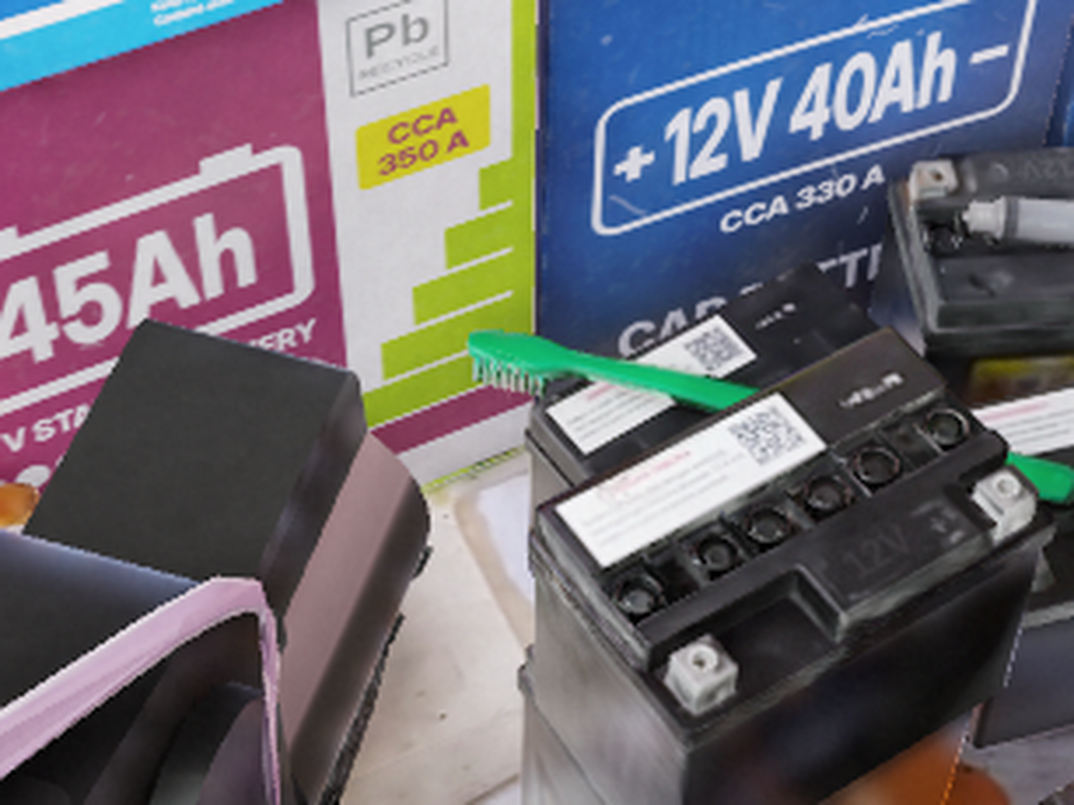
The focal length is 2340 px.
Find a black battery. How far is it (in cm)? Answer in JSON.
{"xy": [778, 579], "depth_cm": 55.4}
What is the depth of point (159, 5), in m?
0.588
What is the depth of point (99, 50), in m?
0.587
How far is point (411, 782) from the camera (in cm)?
73.2
